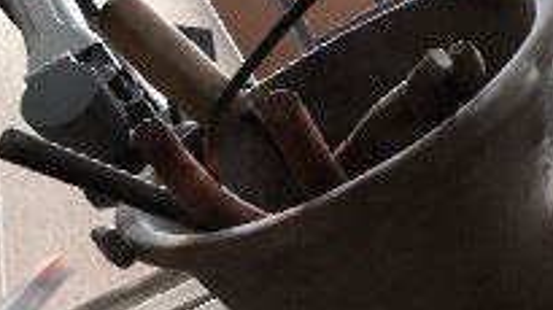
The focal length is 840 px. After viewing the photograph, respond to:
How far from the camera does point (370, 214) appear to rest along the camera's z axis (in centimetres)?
31.8

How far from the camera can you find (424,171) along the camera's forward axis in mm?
300

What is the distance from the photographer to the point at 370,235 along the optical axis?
0.324 m

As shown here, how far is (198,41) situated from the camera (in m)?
0.667

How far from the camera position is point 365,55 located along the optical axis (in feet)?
1.722

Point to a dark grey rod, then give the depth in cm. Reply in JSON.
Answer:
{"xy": [130, 187], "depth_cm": 40.8}

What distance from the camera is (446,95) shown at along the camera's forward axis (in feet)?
1.037

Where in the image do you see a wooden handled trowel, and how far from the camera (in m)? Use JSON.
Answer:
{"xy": [200, 79], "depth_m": 0.503}

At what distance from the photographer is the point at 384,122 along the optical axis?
34.2cm

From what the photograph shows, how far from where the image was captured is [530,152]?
342 mm

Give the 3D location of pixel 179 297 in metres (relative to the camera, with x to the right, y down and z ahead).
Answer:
(-0.091, 0.137, 0.825)

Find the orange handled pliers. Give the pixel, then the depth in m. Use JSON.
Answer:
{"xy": [179, 163], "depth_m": 0.306}

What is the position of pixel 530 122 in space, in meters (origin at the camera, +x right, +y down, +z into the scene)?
(0.104, -0.014, 0.340)
